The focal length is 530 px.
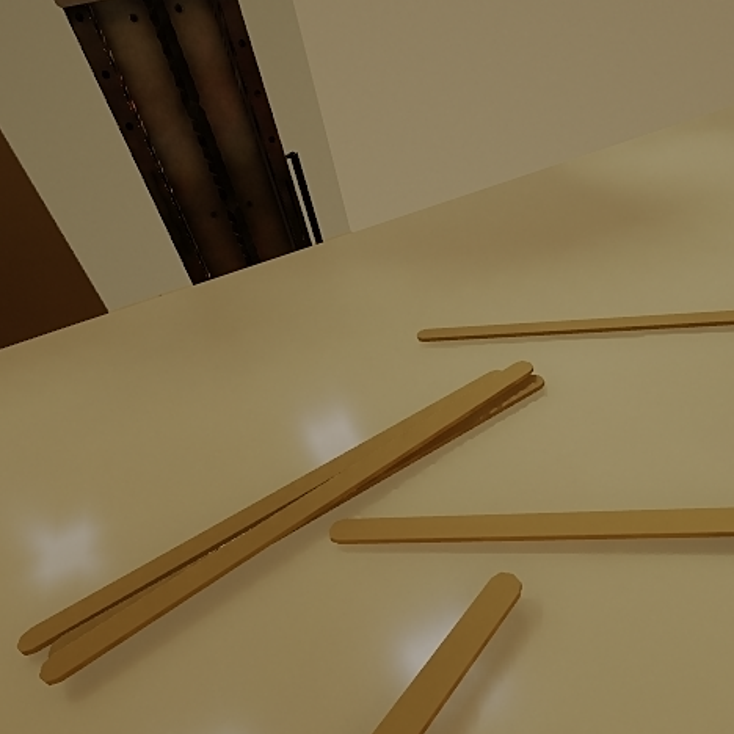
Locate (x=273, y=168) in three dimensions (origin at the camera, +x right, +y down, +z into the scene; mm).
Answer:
(-92, -200, 575)

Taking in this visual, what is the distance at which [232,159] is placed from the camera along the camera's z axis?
1.947 ft

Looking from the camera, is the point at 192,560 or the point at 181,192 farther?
the point at 181,192

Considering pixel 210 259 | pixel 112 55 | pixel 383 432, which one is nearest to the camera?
pixel 383 432

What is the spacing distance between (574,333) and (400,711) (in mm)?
100

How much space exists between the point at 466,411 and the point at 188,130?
0.554m

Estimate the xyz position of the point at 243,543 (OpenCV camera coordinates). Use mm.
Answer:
(-22, 32, 95)

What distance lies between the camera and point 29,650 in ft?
0.295

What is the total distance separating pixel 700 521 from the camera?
0.077 metres

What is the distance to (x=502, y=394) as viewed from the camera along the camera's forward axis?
0.384 feet

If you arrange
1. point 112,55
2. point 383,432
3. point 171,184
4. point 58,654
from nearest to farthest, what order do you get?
point 58,654 → point 383,432 → point 112,55 → point 171,184

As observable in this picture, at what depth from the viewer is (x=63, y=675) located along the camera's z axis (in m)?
0.082

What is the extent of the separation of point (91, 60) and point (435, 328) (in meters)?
0.491

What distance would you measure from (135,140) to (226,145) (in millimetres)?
91

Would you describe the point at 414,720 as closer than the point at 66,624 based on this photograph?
Yes

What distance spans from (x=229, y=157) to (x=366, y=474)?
561 millimetres

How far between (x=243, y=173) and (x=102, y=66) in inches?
5.80

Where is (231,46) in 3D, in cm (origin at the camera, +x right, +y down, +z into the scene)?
(-12.0, -29.0, 52.8)

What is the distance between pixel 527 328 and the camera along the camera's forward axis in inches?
5.40

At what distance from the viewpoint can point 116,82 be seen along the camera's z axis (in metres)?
0.506

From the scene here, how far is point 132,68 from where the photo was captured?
53.5 cm

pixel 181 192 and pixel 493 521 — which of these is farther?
pixel 181 192

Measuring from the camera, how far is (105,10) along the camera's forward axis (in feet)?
1.681
